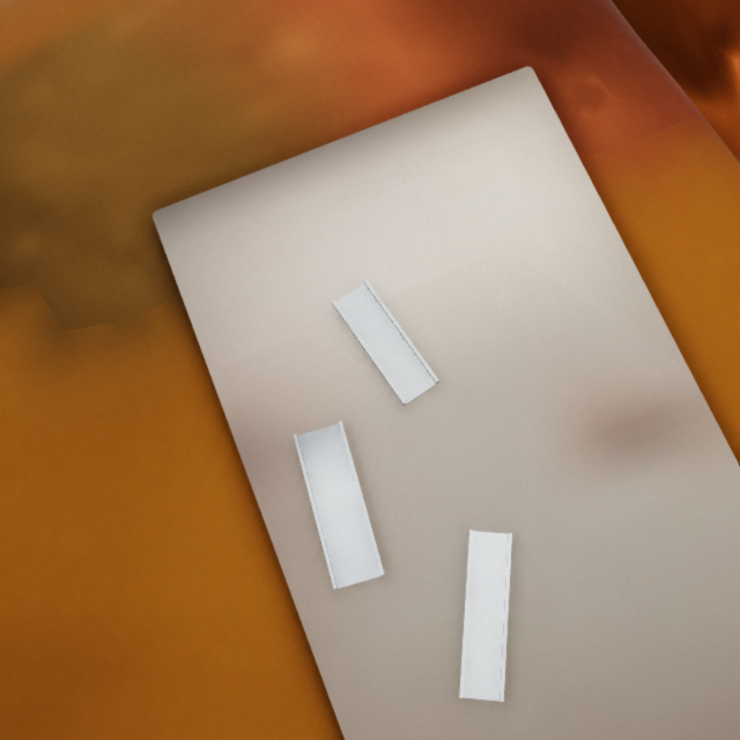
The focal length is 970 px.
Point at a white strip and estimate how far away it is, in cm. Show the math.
Pixel: (339, 546)
Edge pixels: (317, 430), (359, 582)
Size in the image = √((359 - 317)² + (582 - 430)²) = 158 px
Physical size ≈ 6.1 cm
Distance from the camera = focal length · physical size / size in the image = 970 · 6.1 / 158 = 37.4 cm
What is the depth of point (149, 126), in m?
0.436
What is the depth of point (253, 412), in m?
0.389
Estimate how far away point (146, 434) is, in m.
0.398
